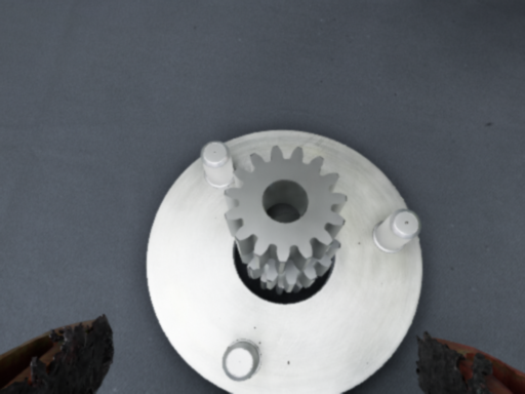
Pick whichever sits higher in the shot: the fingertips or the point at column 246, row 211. The point at column 246, row 211
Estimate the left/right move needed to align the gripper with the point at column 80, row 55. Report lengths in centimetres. left: 11.5
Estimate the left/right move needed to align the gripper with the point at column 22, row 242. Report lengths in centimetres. left: 12.8
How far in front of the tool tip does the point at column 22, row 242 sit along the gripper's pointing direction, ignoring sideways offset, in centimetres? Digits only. 12.7
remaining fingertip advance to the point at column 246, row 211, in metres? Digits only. 0.055
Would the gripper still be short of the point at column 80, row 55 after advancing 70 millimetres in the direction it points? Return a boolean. True
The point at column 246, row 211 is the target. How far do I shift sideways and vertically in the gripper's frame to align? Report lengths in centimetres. left: 0.7, up: 2.4
